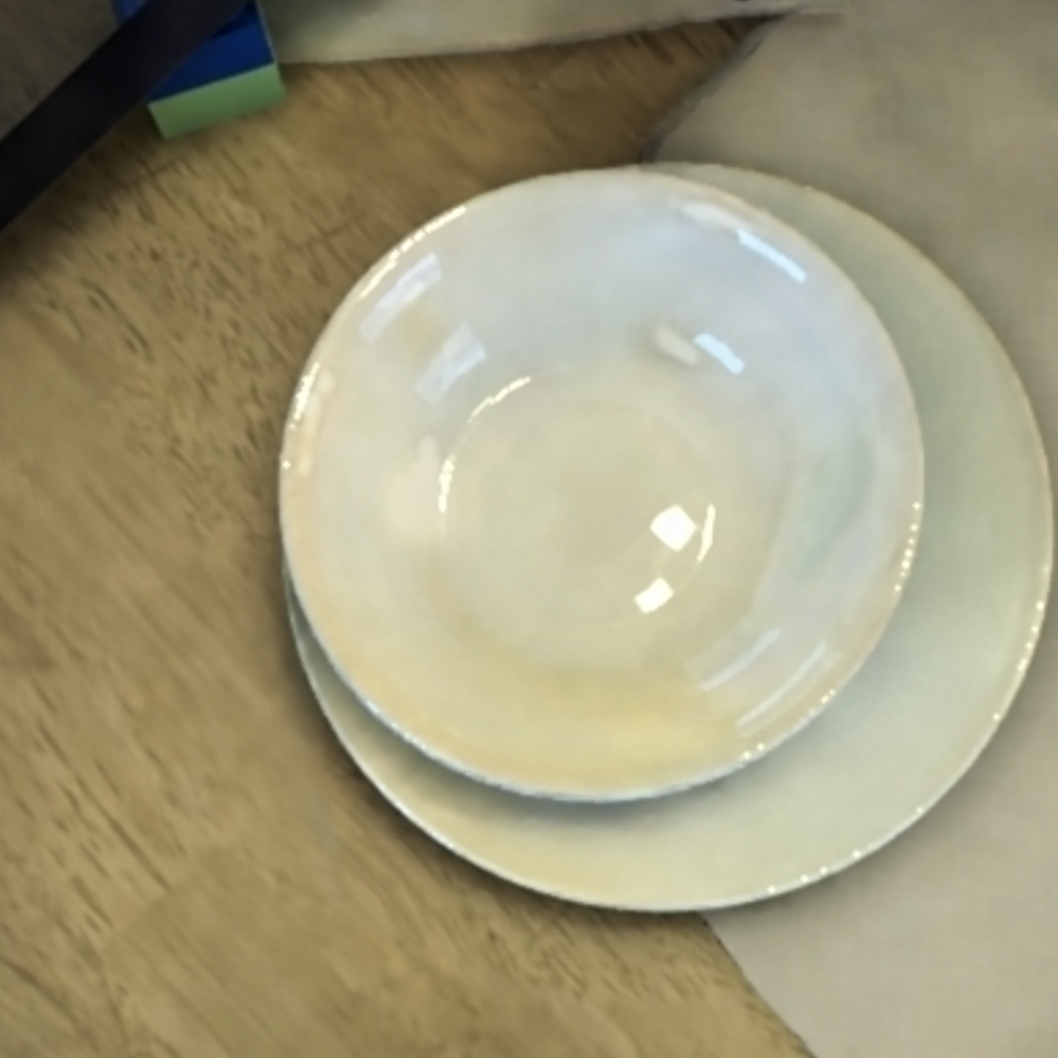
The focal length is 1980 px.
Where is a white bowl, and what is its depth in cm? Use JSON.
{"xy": [571, 401], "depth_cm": 45.8}
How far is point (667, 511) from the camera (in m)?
0.45
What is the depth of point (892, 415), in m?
0.42
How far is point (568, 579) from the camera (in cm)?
45.3
